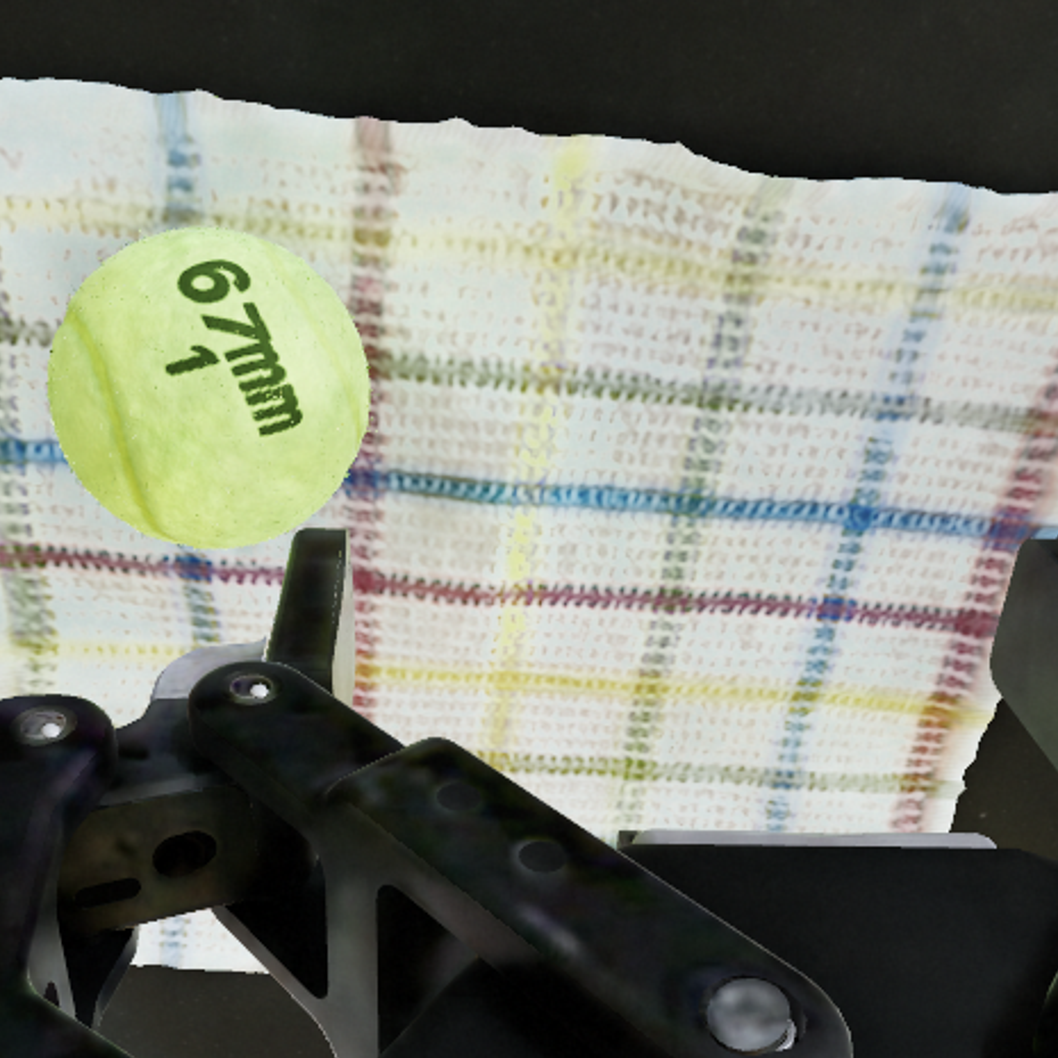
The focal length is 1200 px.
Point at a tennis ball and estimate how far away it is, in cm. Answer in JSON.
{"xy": [210, 435], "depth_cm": 22.5}
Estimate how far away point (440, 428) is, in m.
0.292
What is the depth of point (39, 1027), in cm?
7.7
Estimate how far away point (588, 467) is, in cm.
29.7
